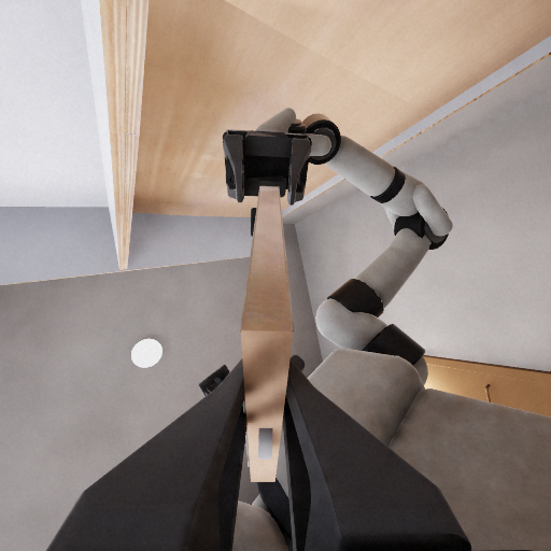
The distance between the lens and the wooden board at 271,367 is 8cm.
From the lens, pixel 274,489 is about 22cm away.
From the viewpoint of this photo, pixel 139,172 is 110cm away.
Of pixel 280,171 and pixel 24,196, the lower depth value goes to pixel 280,171.
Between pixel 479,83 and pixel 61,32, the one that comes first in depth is pixel 61,32.
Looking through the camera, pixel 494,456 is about 18cm away.
